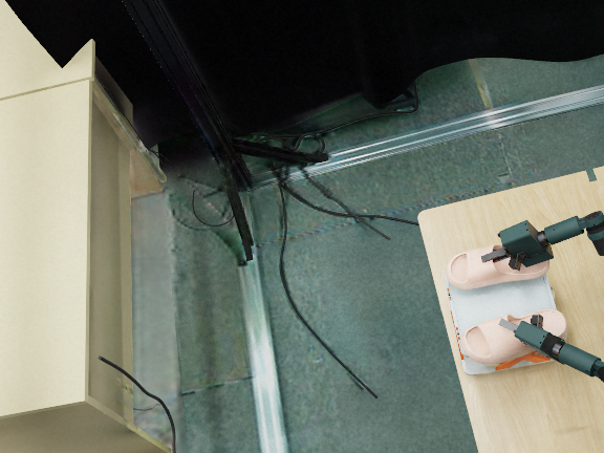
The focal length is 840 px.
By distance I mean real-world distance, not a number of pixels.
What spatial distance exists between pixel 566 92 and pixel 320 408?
1590 millimetres

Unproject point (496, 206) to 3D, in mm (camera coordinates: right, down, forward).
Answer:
(581, -61, 2516)

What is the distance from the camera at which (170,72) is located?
2789 millimetres

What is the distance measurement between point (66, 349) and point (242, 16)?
1.32 m

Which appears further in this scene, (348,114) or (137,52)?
(348,114)

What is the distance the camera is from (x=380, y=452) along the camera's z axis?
9.483 ft

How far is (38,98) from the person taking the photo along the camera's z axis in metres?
2.97

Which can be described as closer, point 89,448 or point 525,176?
point 89,448

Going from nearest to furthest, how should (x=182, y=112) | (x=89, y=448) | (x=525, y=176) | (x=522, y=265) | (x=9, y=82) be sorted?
(x=522, y=265) < (x=89, y=448) < (x=9, y=82) < (x=525, y=176) < (x=182, y=112)

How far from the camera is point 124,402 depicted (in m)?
2.75

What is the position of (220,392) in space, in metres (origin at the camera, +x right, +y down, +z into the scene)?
(-0.302, 0.617, 3.115)

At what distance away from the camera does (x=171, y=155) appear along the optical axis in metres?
3.66

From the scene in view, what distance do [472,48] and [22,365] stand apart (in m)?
2.15

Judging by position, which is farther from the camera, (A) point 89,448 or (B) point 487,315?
(A) point 89,448

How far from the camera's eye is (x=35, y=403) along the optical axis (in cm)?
243.2

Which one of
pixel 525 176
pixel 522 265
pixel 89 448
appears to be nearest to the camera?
pixel 522 265

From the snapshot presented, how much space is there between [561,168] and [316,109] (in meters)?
1.02

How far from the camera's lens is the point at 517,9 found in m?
3.22

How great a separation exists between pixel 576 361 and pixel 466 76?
1861 mm

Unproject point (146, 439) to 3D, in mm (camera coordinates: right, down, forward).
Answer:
(-524, 717, 2821)

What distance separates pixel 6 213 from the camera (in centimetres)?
276.8

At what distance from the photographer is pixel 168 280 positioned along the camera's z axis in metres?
3.38

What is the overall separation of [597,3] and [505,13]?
33.1 centimetres
